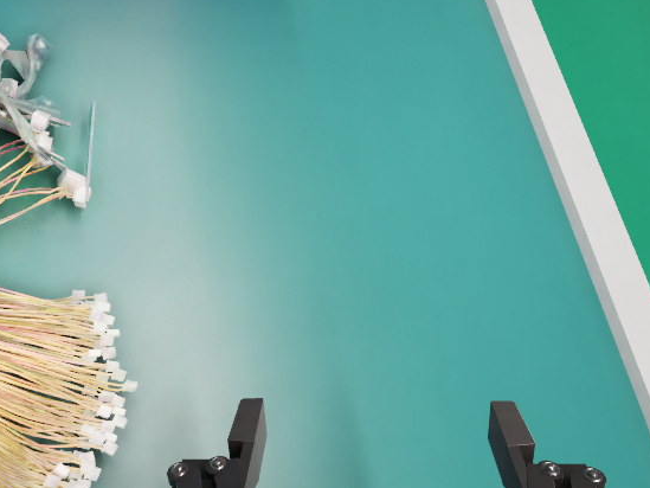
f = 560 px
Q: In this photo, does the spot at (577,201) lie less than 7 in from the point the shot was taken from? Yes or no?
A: no
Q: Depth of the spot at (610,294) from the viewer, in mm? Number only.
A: 348
